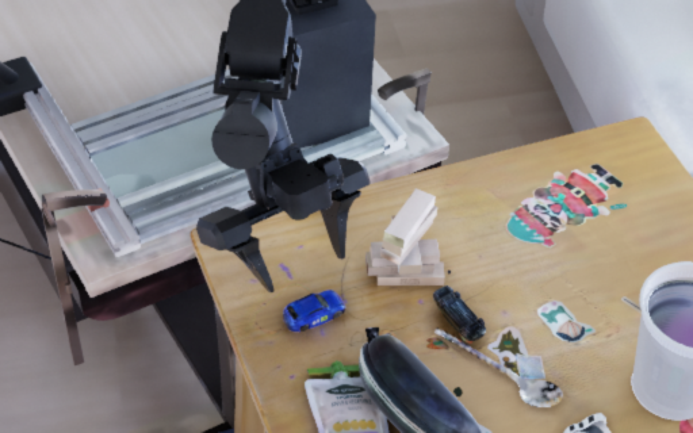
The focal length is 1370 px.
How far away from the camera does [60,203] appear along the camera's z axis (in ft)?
6.060

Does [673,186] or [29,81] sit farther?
[29,81]

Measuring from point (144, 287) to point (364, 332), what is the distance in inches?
21.49

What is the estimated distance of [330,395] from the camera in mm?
1421

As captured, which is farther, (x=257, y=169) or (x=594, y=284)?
(x=594, y=284)

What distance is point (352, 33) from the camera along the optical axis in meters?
1.885

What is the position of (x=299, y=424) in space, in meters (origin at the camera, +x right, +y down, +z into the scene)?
(-0.048, 0.215, 1.415)

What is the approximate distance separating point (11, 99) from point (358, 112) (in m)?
0.528

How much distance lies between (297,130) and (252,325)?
53.3 cm

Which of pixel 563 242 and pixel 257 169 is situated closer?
pixel 257 169

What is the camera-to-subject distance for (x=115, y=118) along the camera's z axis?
2.053m

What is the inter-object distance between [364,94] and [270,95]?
2.045 ft

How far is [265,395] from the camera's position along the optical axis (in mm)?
1438

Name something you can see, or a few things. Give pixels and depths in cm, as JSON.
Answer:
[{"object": "black toy car", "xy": [444, 299], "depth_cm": 150.6}, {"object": "black glasses case", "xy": [398, 378], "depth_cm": 137.4}, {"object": "translucent plastic cup", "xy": [667, 380], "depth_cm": 137.8}, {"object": "spoon", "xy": [548, 397], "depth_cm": 143.7}, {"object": "wooden block", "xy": [386, 279], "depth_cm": 153.7}]

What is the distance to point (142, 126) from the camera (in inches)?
79.83

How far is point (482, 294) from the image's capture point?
1.541 meters

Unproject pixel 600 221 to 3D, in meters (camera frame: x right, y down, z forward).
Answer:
(0.302, 0.006, 1.623)

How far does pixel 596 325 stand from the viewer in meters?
1.515
